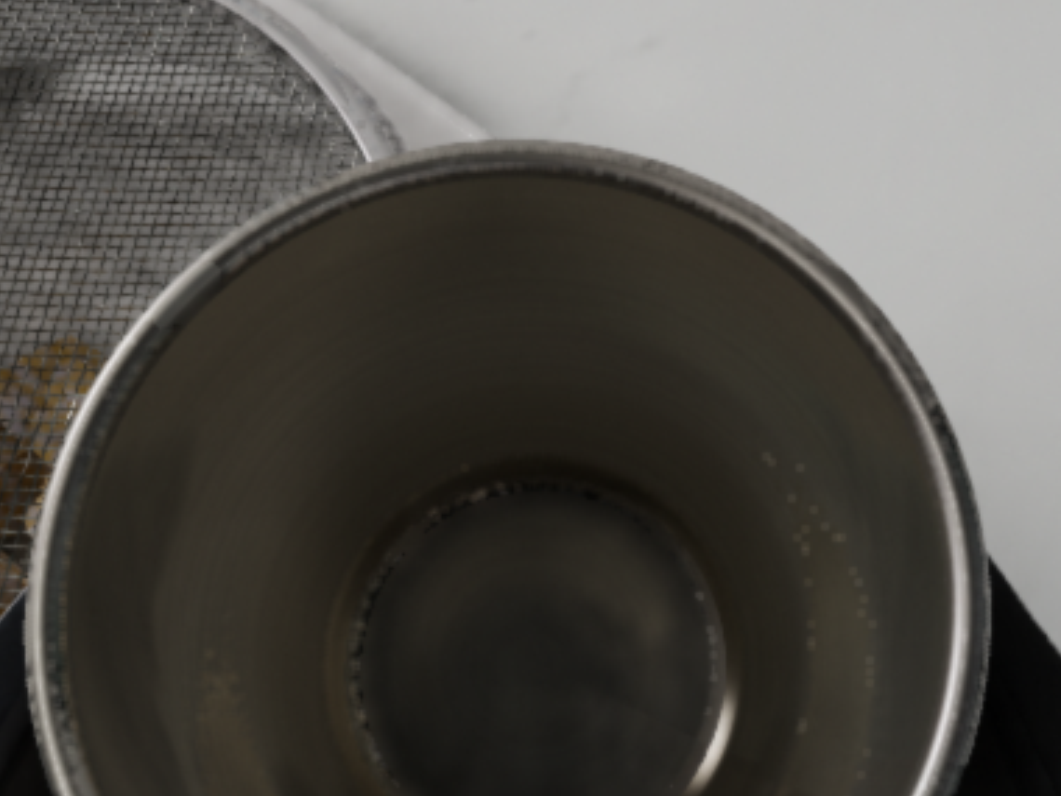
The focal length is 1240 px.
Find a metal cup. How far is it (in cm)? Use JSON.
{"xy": [551, 682], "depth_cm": 15.1}
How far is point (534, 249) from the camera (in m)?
0.112
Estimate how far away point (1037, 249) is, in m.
0.279
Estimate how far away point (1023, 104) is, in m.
0.293
